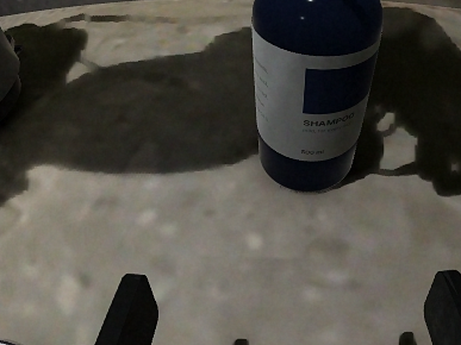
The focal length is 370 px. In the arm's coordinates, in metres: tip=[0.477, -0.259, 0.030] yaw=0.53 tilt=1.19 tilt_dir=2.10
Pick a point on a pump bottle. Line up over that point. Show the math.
Pump bottle: at (310, 111)
Where the gripper would land: (285, 331)
Error right in the image ≈ 0.012 m
Error up in the image ≈ 0.097 m
Image right, in the arm's axes = (cos(yaw), sin(yaw)) = (cos(0.53), sin(0.53)) = (0.863, 0.506)
Image up, in the arm's axes = (-sin(yaw), cos(yaw)) = (-0.506, 0.863)
Move = error right · image right + error up · image up = 0.012 · (0.863, 0.506) + 0.097 · (-0.506, 0.863) = (-0.039, 0.090) m
Target = tip + move = (0.477, -0.259) + (-0.039, 0.090) = (0.438, -0.169) m
Distance to move = √((-0.039)² + 0.090²) = 0.098 m
Lined up to begin with (within 0.02 m)? 0.098 ≥ 0.02, so no
